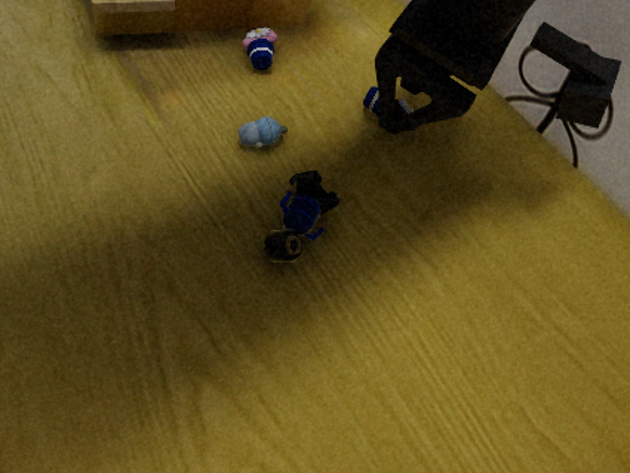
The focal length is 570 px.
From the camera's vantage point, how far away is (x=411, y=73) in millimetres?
358

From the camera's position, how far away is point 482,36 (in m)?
0.343

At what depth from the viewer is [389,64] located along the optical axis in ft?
1.181

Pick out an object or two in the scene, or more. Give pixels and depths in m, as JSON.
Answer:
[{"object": "toy character", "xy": [309, 194], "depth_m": 0.372}]

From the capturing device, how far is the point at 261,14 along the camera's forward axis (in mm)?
477

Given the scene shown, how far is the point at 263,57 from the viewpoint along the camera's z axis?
44.4 cm

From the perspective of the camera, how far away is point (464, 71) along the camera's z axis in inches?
13.20

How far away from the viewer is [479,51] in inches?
13.65

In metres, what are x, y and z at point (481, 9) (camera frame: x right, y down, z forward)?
(0.094, -0.132, 0.326)

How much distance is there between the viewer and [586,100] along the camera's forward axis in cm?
34.9
